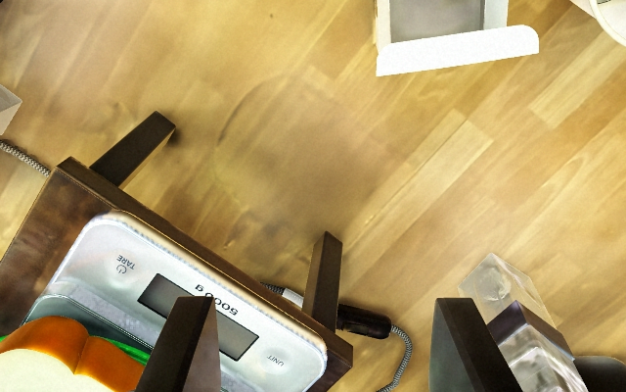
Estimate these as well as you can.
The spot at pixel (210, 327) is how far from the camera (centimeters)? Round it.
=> 10
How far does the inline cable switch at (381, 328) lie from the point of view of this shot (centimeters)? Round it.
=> 46
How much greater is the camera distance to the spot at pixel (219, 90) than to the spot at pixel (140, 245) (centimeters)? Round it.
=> 13
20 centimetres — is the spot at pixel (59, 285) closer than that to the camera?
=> no
